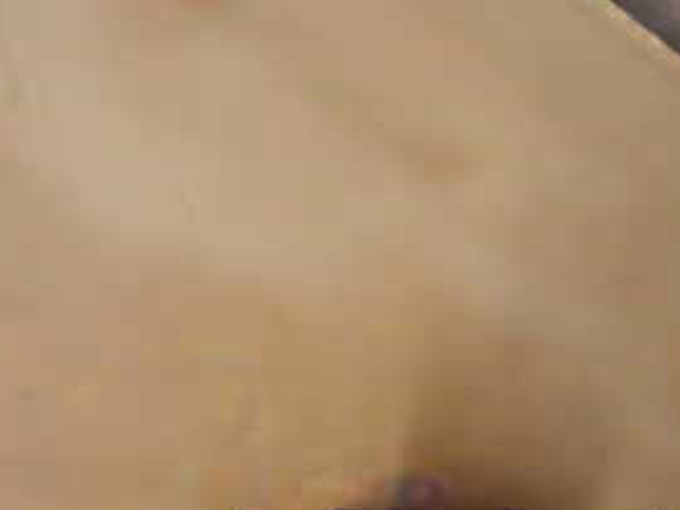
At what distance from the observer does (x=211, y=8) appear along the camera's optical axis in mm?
112

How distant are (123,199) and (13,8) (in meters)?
0.033

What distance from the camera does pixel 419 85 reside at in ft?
0.375

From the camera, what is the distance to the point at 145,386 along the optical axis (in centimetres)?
12.4

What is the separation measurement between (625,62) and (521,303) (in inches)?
1.64

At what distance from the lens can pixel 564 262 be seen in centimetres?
11.9

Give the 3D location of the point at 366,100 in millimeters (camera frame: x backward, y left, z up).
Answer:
(-115, -4, 25)

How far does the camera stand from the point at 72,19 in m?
0.113

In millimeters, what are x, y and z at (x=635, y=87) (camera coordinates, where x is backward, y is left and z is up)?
(-114, -47, 26)

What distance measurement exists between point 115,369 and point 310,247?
39 millimetres

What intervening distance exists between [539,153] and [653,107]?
1.9cm

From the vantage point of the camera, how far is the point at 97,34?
0.113 meters

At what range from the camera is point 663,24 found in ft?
0.418

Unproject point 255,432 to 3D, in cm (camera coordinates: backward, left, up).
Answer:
(-12.5, 1.5, -3.0)

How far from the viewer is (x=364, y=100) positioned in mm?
115

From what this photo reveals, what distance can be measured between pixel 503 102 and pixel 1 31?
3.13 inches

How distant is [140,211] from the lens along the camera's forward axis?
118 millimetres
